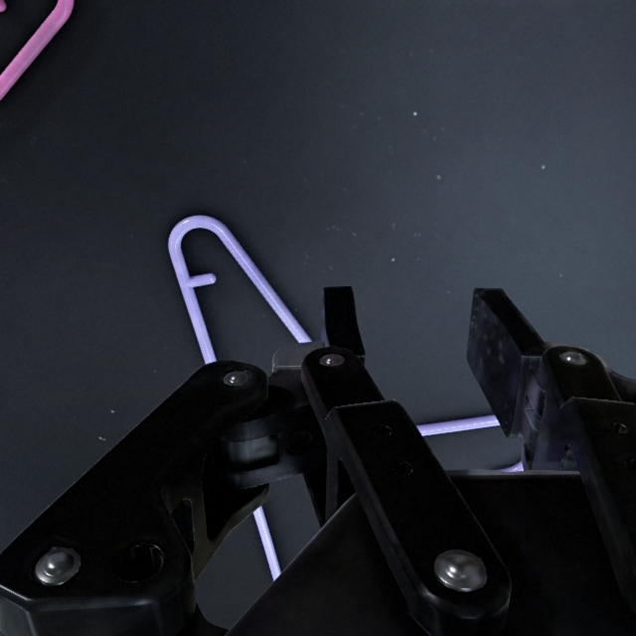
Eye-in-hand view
the purple coat hanger at pixel <196, 281> observed depth: 376 mm.
camera distance difference the spot at pixel <428, 270> vs the pink coat hanger at pixel <33, 47>: 59 mm.
deeper object, the spot at pixel <35, 70> vs the spot at pixel <182, 422>: The spot at pixel <35, 70>.
point-to-point distance the spot at pixel <284, 602>–the purple coat hanger at pixel <196, 281>: 311 mm.
foreground pick, the spot at pixel <187, 573> vs the spot at pixel <345, 126>: The spot at pixel <187, 573>.
distance from camera to the spot at pixel <284, 602>: 76 mm.
